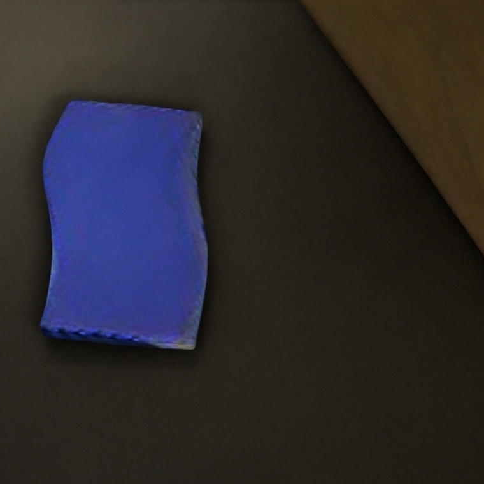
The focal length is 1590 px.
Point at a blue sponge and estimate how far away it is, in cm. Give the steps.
Pixel: (117, 202)
Opposite edges: (123, 345), (127, 103)
Span in the image = √((127 − 123)² + (345 − 103)²) = 242 px
True span ≈ 11.7 cm
Distance = focal length × true span ÷ span in the image = 1590 × 11.7 ÷ 242 = 76.9 cm
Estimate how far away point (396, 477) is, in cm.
71.7
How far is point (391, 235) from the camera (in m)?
0.756
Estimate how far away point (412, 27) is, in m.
0.681
